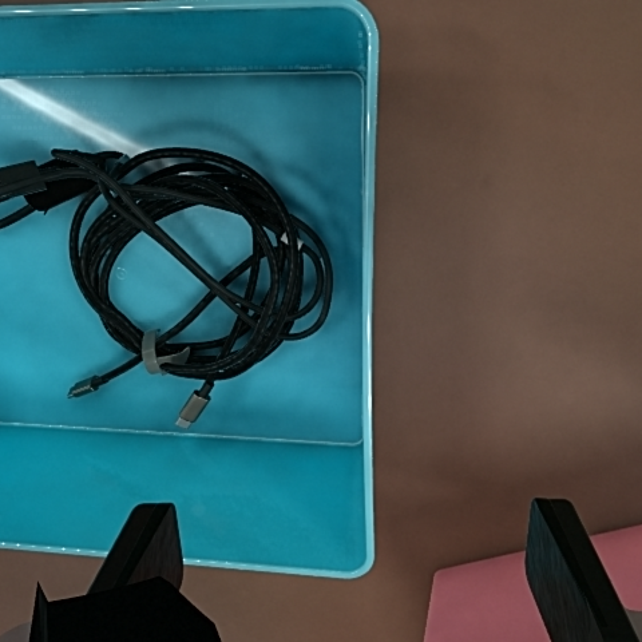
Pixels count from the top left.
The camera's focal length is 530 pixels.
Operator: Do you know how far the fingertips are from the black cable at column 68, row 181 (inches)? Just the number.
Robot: 10.2
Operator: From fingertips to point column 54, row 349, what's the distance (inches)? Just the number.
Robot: 11.5
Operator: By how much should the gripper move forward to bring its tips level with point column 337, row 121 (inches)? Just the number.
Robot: 7.5
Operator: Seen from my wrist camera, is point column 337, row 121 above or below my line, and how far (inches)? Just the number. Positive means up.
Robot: 3.8
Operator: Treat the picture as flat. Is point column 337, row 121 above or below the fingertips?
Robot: above
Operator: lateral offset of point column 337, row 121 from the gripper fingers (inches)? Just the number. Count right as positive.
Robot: -0.4
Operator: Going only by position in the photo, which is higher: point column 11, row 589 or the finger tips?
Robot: the finger tips
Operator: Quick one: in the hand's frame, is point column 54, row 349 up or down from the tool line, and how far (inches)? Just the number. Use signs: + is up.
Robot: -1.6
